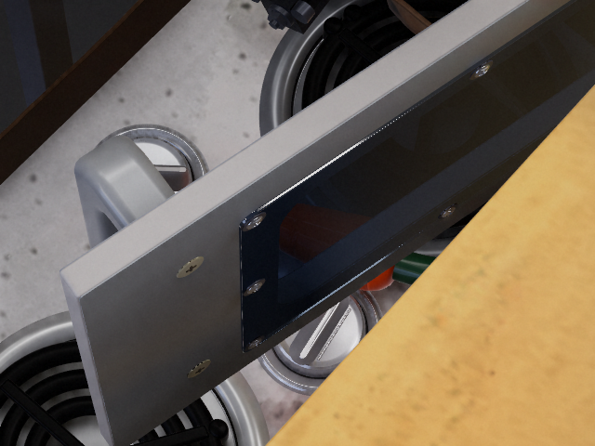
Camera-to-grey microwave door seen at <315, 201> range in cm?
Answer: 60.0
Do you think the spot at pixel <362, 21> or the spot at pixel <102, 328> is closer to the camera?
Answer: spot at pixel <102, 328>
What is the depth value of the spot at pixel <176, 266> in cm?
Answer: 57.6
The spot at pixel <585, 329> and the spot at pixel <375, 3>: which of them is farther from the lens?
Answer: spot at pixel <375, 3>
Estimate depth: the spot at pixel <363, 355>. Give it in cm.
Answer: 53.3
